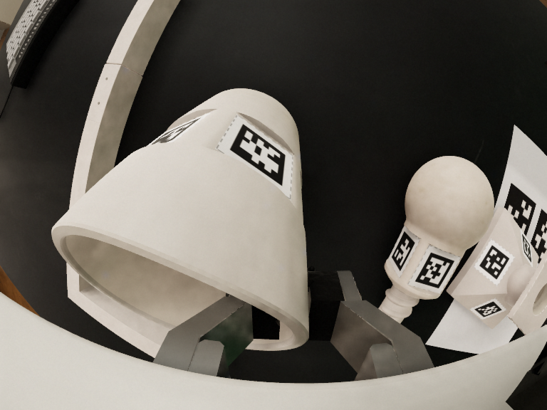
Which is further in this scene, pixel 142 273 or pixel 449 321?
pixel 449 321

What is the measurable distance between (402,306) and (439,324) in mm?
78

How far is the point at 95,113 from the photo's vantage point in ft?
0.471

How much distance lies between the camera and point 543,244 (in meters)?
0.136

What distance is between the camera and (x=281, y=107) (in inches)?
4.39

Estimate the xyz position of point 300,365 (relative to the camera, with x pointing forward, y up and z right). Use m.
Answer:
(0.179, -0.138, 0.024)

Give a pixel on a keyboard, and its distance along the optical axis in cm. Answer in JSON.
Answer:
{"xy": [30, 70], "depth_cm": 17.8}

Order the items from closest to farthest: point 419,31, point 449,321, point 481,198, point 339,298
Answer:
point 339,298 → point 481,198 → point 419,31 → point 449,321

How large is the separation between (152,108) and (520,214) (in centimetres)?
32.7

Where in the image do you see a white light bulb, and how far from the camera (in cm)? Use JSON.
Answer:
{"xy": [456, 203], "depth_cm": 9.8}

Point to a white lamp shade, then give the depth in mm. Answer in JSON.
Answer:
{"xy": [134, 237], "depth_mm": 37}

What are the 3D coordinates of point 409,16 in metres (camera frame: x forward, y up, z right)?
(0.134, 0.152, 0.109)

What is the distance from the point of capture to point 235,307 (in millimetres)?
59

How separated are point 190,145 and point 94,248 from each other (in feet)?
0.186

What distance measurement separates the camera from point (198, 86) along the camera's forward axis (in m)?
0.162

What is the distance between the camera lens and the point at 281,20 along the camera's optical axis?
0.149m

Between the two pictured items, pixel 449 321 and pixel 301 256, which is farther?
pixel 449 321

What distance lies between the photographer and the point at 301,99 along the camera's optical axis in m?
0.155

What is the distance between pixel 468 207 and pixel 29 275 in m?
0.484

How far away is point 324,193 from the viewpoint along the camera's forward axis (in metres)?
0.161
